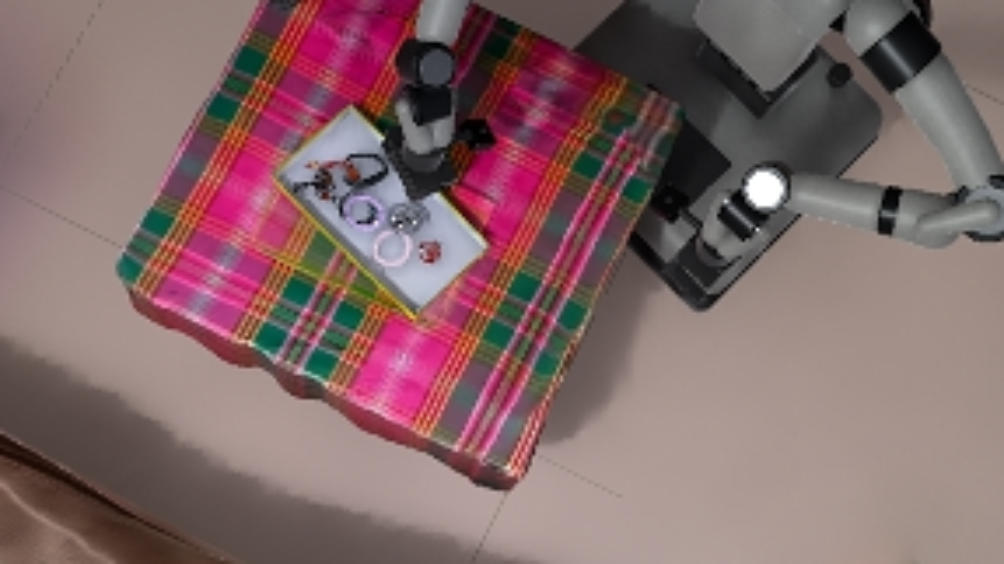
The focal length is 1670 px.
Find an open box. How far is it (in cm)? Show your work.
Position in the image: (344, 138)
Edge pixels: (307, 140), (450, 283)
Span in the image = sqrt((450 - 307)**2 + (283 - 140)**2) = 202 px
Actual span ~ 28.9 cm
Distance = focal length * actual span / span in the image = 1670 * 28.9 / 202 = 238.9 cm
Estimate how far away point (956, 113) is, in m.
2.049
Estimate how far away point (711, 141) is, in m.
2.854
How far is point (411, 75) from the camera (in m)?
2.114
